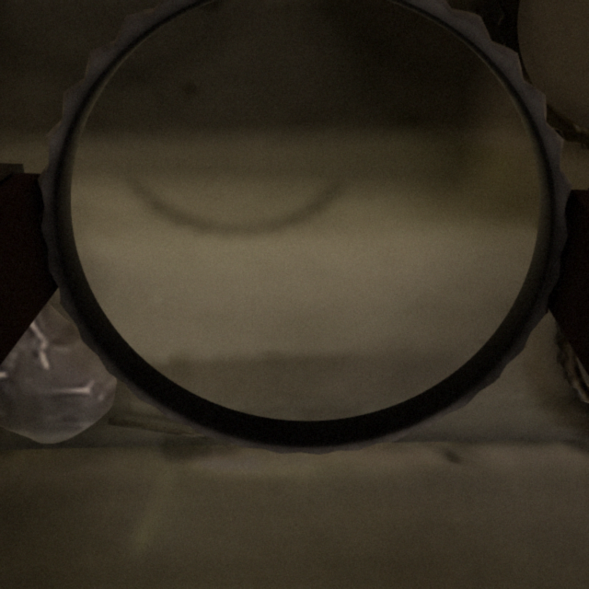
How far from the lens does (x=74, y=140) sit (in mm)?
78

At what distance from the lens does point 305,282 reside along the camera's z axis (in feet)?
0.549

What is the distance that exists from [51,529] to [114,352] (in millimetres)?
88

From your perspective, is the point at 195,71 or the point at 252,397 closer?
the point at 195,71

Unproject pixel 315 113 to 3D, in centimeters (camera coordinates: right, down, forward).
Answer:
(0.4, -3.9, 14.9)

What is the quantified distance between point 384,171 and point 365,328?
0.040 m

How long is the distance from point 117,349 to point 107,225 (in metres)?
0.077

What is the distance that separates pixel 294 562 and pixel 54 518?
5.9 cm

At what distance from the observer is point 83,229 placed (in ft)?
0.532

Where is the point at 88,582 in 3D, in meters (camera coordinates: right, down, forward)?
(-0.042, 0.058, 0.142)

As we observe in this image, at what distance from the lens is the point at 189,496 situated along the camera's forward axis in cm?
16.8

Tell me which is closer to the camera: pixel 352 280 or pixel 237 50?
pixel 237 50

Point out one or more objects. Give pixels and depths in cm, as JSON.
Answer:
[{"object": "dark grey bangle", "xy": [141, 371], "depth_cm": 9.3}]

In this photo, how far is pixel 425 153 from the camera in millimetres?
152

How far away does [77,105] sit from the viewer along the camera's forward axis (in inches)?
2.93

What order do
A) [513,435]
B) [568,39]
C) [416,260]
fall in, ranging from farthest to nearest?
[513,435] > [416,260] > [568,39]

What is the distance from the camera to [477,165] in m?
0.153

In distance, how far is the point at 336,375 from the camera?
17.9 cm
